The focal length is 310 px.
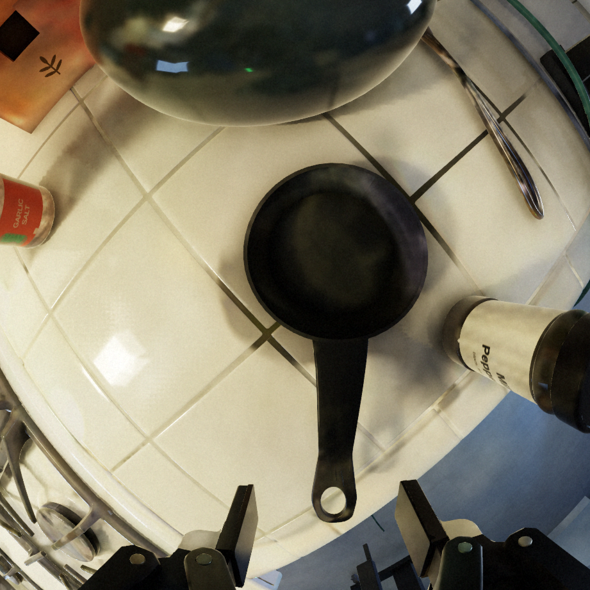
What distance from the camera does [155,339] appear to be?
17.1 cm

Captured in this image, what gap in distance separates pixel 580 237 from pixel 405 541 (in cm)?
24.7

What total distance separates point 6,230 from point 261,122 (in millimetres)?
163

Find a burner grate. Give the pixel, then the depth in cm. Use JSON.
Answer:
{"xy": [22, 423], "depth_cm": 17.6}

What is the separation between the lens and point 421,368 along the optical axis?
0.173 meters

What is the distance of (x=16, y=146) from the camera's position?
160 millimetres

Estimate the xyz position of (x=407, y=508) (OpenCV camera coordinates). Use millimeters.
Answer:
(40, 79, 89)

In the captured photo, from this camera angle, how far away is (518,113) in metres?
0.160

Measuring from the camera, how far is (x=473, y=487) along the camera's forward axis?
116.5 cm

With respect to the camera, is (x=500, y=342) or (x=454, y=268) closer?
(x=500, y=342)

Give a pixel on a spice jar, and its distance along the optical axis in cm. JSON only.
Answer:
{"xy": [1, 202], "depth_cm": 11.1}

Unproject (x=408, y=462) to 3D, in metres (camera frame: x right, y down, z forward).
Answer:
(0.075, 0.114, 0.177)

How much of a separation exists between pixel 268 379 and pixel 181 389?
2.14 inches

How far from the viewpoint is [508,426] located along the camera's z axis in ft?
3.743

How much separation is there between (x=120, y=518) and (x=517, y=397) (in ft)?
5.081

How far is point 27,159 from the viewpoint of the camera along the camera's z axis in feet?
0.528

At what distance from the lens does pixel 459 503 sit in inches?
46.12

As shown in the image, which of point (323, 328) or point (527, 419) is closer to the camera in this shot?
point (323, 328)

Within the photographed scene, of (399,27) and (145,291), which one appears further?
(145,291)
